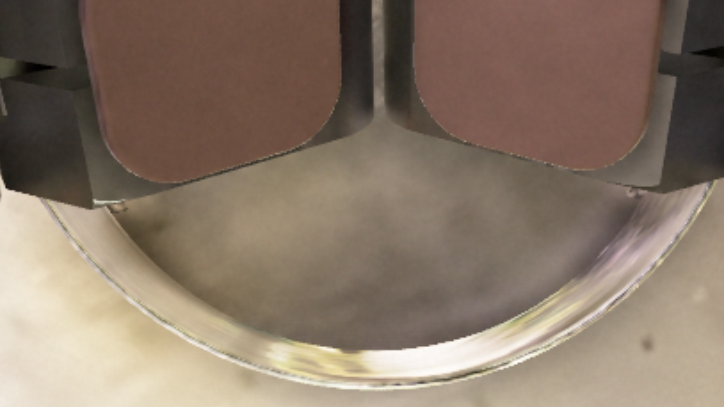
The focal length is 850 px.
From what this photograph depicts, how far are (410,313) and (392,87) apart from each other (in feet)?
0.192

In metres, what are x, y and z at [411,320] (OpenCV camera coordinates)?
(0.010, 0.023, 0.164)

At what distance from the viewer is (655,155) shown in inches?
3.89

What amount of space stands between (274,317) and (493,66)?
0.257 ft

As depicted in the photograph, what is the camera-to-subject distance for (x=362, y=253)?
16.4 centimetres

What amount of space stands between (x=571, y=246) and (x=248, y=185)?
64 millimetres

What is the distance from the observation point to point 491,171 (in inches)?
6.43

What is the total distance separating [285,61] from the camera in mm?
105

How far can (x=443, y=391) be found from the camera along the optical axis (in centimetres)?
16.4

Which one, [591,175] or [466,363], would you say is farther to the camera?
[466,363]

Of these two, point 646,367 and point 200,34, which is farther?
point 646,367

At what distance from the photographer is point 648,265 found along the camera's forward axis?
136mm

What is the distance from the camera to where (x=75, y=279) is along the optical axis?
0.163 m

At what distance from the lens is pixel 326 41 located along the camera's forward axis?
0.351 ft

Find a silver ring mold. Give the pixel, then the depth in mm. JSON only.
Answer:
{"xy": [136, 278], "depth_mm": 145}

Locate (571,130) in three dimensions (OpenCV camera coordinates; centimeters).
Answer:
(2.5, -0.9, 10.1)

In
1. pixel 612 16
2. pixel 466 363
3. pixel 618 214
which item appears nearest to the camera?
pixel 612 16

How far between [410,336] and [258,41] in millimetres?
80
